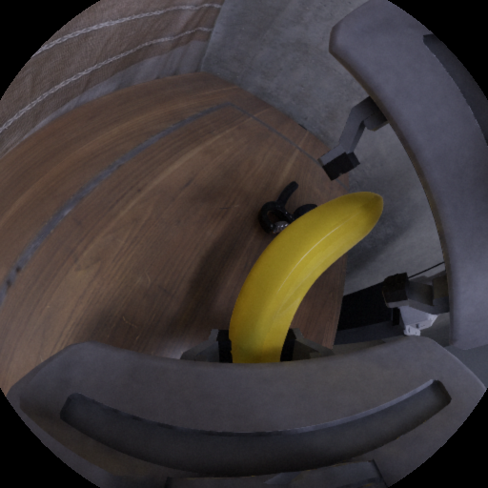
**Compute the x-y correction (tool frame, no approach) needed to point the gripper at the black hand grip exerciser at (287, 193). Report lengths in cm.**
Shift 7.6 centimetres to the right and 14.2 centimetres up.

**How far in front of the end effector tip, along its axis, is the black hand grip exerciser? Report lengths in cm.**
Close to 24.9 centimetres.

